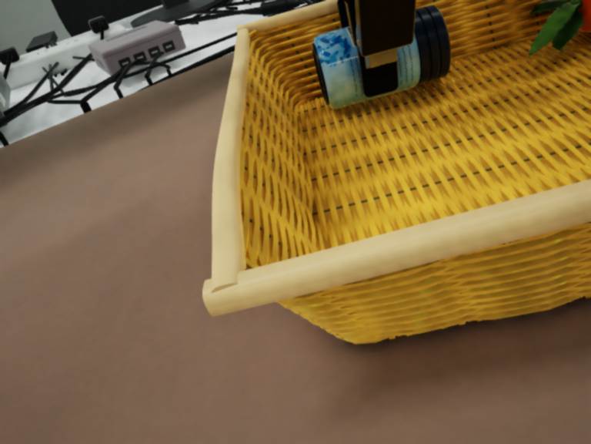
What depth would a depth sensor at the camera report for the grey box seen at (x=156, y=45)? Answer in centimetres. Round it. Write numbers in words.
sixty-one centimetres
How far does the surface at (x=89, y=440) lie from the point of view of this shot? Answer in centimetres. Round it. Write numbers in words.
seventeen centimetres
Camera-to-surface at (x=464, y=412) range? Answer in centimetres. Round it. Write numbers in words.
fourteen centimetres
Which of the surface at (x=311, y=357) or the surface at (x=563, y=119) is the shorter distance from the camera?
the surface at (x=311, y=357)
Distance from camera: which is greater, the surface at (x=266, y=28) or the surface at (x=4, y=387)?
the surface at (x=266, y=28)
From the camera, how far is the surface at (x=354, y=324)? Answer in centimetres. Round it. Write numbers in words.
fifteen centimetres
